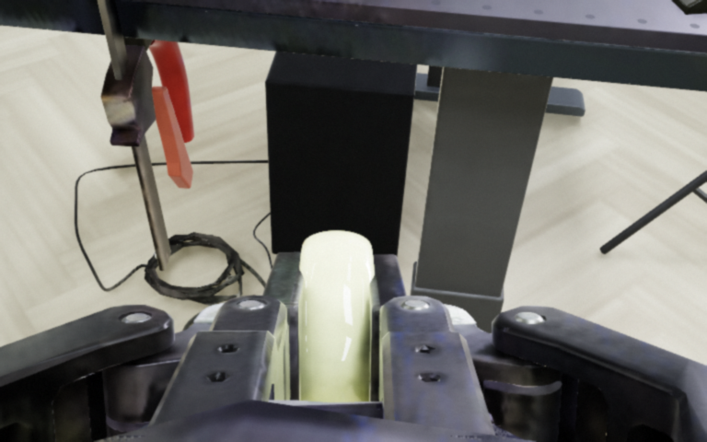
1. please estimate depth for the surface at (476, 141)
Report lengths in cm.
59.7
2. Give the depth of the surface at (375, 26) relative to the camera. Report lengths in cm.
47.2
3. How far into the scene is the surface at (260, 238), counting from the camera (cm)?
143.8
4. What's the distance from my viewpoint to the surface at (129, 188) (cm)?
152.7
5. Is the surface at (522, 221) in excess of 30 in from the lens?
yes
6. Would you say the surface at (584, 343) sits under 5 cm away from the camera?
no
